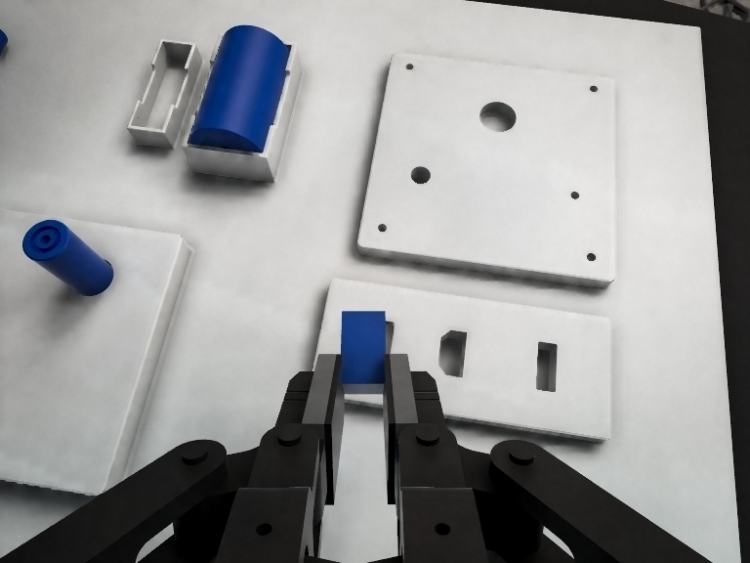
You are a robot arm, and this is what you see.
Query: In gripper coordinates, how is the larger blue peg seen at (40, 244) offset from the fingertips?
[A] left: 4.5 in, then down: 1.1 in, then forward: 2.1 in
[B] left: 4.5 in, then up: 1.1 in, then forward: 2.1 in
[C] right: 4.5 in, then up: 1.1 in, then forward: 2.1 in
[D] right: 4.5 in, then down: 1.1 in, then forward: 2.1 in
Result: B
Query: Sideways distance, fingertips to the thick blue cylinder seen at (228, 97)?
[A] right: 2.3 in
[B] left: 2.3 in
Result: B
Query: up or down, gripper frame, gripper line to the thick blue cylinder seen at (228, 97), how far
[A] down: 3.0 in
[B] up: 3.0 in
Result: B
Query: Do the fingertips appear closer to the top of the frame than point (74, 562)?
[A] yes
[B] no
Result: A
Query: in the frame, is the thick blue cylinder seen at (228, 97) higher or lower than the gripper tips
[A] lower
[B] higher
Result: B
